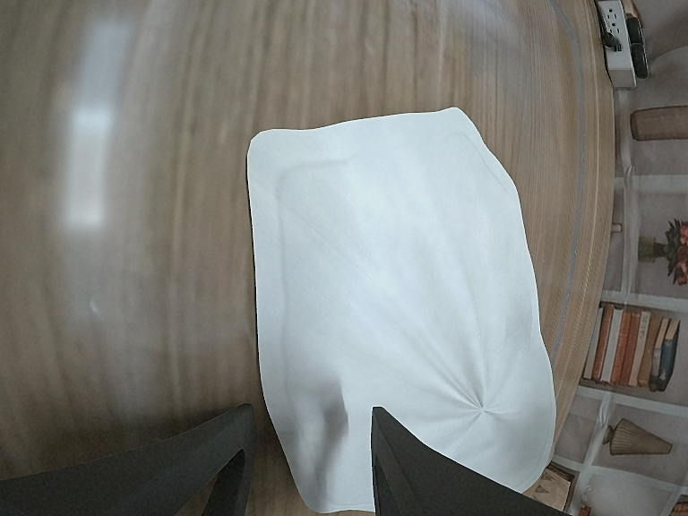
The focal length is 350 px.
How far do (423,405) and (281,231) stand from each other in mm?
103

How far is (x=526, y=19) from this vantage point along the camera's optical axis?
6.92 inches

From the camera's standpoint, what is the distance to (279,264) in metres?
0.092

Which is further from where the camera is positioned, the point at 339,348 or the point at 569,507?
the point at 569,507

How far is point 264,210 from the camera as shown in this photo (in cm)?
8.7

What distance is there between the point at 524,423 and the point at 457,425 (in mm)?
76

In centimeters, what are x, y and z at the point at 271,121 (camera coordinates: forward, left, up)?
(8.6, 1.9, 3.6)

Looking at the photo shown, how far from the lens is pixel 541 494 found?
0.516 meters

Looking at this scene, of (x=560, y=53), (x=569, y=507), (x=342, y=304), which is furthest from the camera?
(x=569, y=507)

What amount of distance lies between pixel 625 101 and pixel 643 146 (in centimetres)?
8.4

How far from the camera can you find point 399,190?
0.112 metres

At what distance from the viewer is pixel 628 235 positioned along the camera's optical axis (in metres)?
0.426

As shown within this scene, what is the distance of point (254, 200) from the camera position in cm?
8.5

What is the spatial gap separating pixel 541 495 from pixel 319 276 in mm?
762

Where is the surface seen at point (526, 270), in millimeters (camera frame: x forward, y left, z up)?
(184, -107, -7)

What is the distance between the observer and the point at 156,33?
0.062 m

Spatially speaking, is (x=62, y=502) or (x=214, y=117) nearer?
(x=62, y=502)
